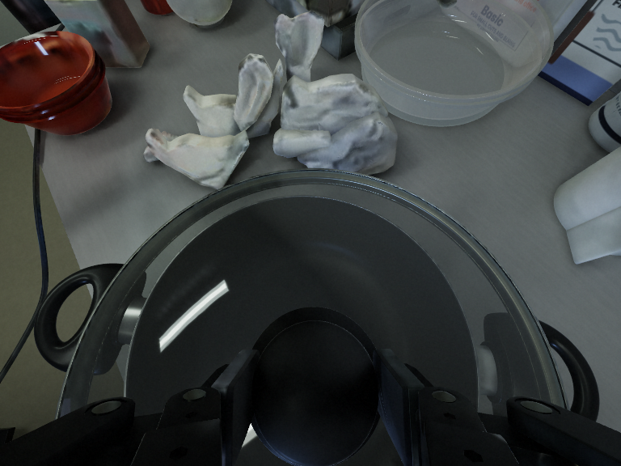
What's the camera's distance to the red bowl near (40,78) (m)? The z-distance from the camera to the red bowl near (40,78) is 0.406m.
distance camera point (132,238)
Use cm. From the lens, point (132,238) is about 33.6cm away.
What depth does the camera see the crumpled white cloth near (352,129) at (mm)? From the lens, the crumpled white cloth near (352,129) is about 331mm away.
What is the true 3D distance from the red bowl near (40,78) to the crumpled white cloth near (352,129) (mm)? Going straight from the red bowl near (40,78) to the crumpled white cloth near (352,129) covers 490mm.
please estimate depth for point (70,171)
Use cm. From where the picture was taken, point (70,171) is about 37.8cm away.
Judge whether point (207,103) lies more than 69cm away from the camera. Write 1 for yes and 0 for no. 0
